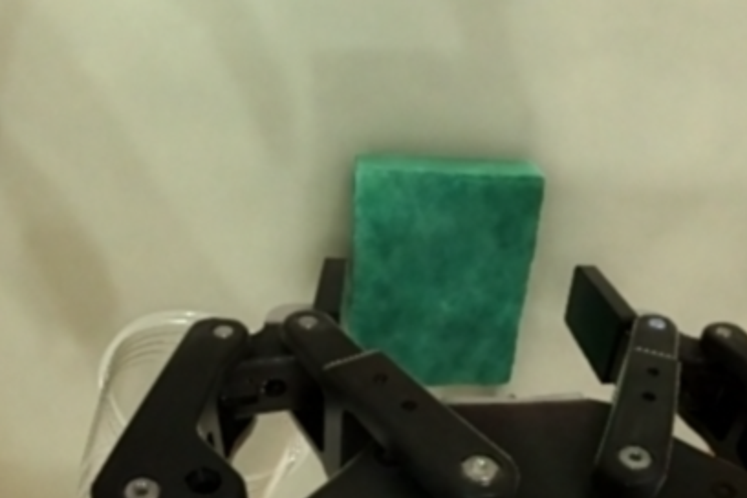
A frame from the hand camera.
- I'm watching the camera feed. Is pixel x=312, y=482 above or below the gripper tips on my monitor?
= below
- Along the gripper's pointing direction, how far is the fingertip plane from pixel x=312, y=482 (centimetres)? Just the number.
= 1.5
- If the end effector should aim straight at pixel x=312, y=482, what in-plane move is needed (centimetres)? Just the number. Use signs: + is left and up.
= 5.7, -11.7
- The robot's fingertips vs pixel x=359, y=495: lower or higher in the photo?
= higher
